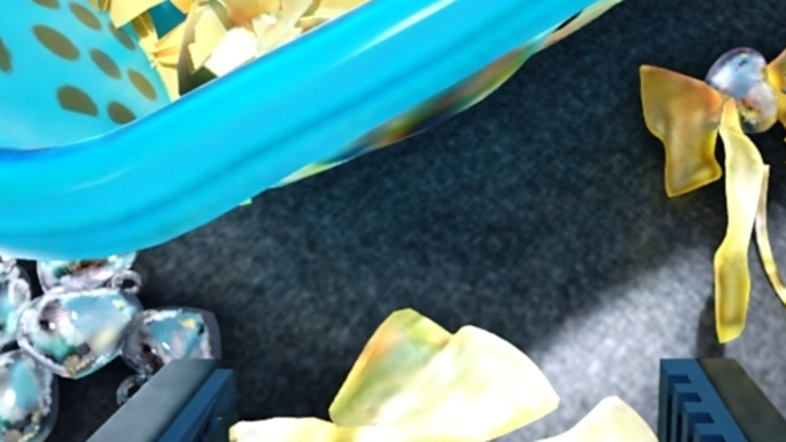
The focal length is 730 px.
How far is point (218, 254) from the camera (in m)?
0.134
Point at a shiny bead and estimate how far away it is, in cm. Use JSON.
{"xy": [69, 325], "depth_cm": 11.2}
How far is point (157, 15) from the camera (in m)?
0.148
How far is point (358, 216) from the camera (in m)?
0.138
